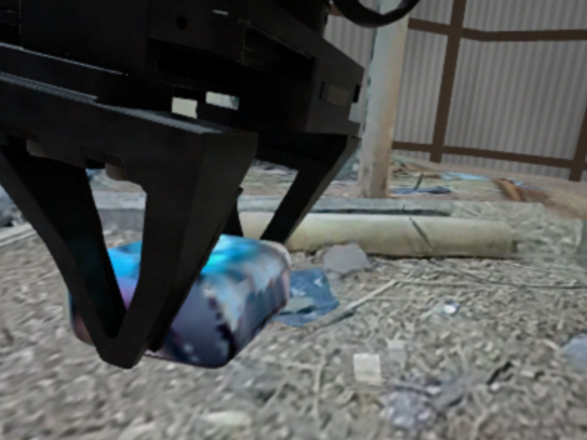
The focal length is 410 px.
Question: For pixel <360, 15> and the grey stone located at <355, 270>, whose distance to the camera is larger?
Answer: the grey stone located at <355, 270>

Question: distance camera pixel <313, 159>
Answer: 0.165 meters

Question: Tell me how far into the scene pixel <272, 42> sits, measured from the camera.
Answer: 0.102 meters

Question: Can you tell how far pixel <141, 64> is from the camera?
Answer: 0.084 meters

Question: Give me the depth of pixel <150, 185>.
Answer: 0.085 meters

Question: From the viewpoint of this shot, is pixel <378, 245> under 1 meter away?
Answer: yes

Question: Need depth of pixel <110, 285> from the camera.
Answer: 0.122 meters

